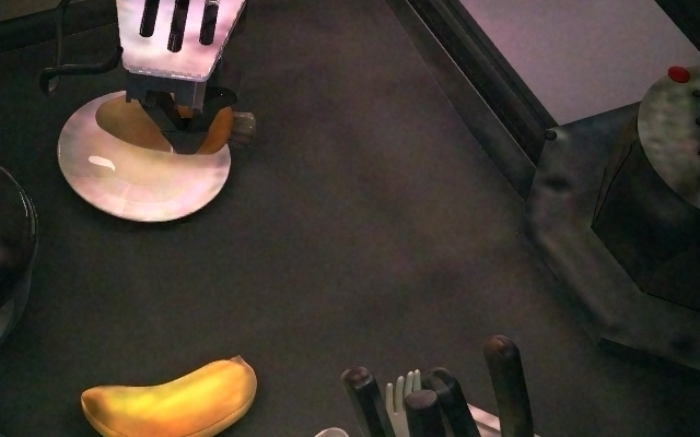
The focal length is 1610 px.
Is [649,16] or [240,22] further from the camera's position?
[649,16]

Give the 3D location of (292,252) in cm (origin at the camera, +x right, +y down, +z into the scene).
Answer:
(-3.3, 2.0, 92.4)

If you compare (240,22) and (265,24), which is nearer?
(240,22)

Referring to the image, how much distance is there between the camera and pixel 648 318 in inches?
35.42

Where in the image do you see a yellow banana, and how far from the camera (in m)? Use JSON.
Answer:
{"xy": [206, 406], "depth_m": 0.810}

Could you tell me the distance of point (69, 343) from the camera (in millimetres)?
859

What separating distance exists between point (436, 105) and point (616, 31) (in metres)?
0.16

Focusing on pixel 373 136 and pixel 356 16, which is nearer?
pixel 373 136

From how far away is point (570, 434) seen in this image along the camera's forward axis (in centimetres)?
87.7

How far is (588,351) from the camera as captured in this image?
91.5 centimetres

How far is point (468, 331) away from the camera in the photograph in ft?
2.98

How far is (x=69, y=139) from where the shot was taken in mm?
931

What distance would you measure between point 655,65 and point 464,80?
0.14 metres

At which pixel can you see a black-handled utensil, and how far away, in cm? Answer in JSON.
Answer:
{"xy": [418, 425], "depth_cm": 66.7}

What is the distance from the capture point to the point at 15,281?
80.4cm

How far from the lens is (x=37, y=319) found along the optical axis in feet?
2.84

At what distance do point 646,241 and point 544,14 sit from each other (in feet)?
0.82

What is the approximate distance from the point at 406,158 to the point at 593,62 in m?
0.17

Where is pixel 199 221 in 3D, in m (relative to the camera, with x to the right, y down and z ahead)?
(-0.087, 0.002, 0.927)
